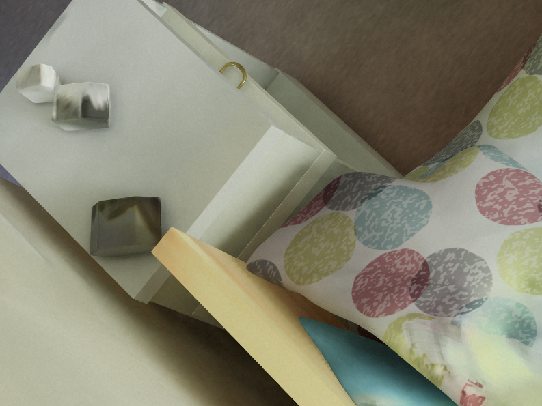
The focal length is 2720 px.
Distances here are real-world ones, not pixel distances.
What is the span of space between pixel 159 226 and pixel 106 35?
1.213 ft

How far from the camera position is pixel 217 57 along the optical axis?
4.569m

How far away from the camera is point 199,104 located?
4.332 m

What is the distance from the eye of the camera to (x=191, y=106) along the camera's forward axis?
4.339m

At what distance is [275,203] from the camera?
443.3cm

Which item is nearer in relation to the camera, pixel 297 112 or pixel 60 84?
pixel 60 84

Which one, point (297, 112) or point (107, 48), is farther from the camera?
point (297, 112)

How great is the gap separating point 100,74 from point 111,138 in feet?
0.379

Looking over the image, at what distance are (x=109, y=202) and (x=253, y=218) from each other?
0.837ft

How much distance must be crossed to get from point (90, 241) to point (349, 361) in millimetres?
488

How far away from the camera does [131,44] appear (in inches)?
174.12

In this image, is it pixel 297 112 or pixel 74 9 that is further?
pixel 297 112

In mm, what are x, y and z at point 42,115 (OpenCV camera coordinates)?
(-375, -144, 4475)

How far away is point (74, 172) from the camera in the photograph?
14.497ft

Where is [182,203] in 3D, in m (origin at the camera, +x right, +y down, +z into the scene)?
(-0.140, 0.000, 4.305)

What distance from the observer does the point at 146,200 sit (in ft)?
14.047

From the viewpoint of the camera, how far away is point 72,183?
4.415m
